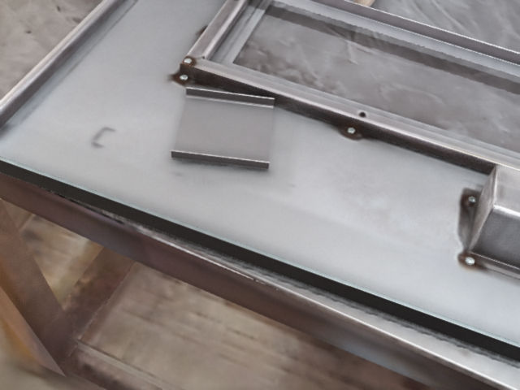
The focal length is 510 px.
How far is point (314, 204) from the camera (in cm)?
40.7
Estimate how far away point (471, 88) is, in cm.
52.5
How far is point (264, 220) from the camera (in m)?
0.393
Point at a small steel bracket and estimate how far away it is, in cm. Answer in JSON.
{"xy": [214, 114], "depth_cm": 45.5}
